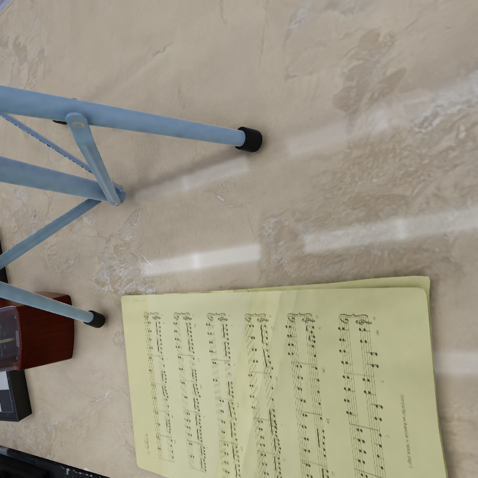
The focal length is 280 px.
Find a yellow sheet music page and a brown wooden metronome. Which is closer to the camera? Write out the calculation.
Yellow sheet music page: at (354, 419), depth ~ 22.2 cm
Brown wooden metronome: at (51, 337), depth ~ 36.7 cm
Depths: 22.2 < 36.7
Closer: yellow sheet music page
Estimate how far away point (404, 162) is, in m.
0.207
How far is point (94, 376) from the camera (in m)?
0.379
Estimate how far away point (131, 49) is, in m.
0.320
